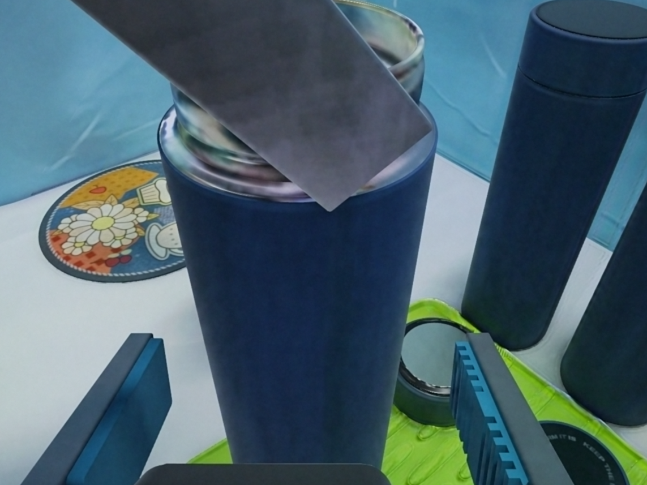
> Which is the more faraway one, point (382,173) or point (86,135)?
Point (86,135) is deeper.
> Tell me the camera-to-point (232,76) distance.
About 7.0 cm from the camera.
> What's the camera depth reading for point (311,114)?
Its depth is about 7.7 cm.
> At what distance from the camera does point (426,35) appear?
Around 51.5 cm.
